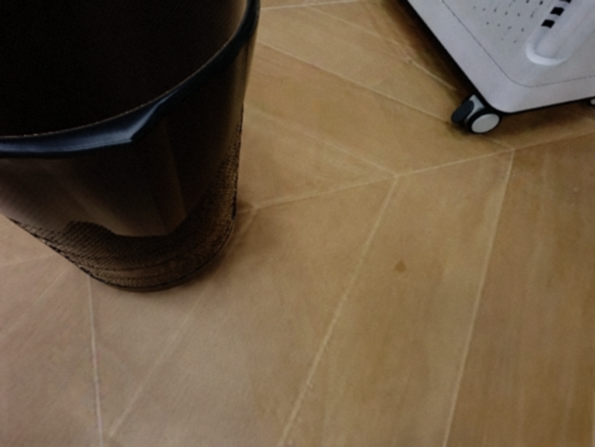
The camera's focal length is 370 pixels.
the surface at (245, 281) range from camera ... 41.1cm
camera-to-surface at (77, 438) distance ... 32.4cm
spatial distance the surface at (121, 291) to the surface at (46, 292) ... 7.4cm
